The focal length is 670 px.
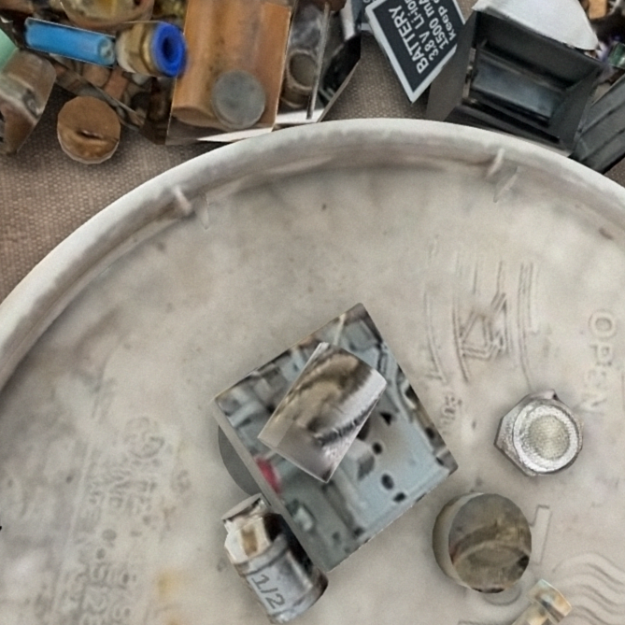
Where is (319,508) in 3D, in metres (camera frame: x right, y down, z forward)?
(0.003, 0.076, 0.254)

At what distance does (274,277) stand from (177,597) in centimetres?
14.5

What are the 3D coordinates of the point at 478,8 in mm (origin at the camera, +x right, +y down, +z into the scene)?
(79, -144, 333)

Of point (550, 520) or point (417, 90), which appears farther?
point (417, 90)

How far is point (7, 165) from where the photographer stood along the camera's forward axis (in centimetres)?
31.1

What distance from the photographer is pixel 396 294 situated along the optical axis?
0.321 metres

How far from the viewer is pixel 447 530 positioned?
0.939 feet

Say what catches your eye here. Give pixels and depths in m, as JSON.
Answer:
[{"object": "fitting", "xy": [160, 49], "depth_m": 0.289}, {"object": "round cap", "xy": [488, 525], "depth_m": 0.291}]

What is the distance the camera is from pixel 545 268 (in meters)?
0.341

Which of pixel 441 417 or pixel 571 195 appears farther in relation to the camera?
pixel 571 195

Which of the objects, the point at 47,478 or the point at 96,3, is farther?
the point at 96,3

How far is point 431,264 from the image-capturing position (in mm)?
328

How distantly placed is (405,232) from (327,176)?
0.152 feet

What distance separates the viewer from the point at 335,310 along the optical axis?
0.314m

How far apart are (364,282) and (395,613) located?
15.2 cm

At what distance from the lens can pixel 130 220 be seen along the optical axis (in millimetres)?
283

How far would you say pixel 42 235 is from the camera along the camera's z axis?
0.306 meters

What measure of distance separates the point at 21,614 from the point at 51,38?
0.765 ft
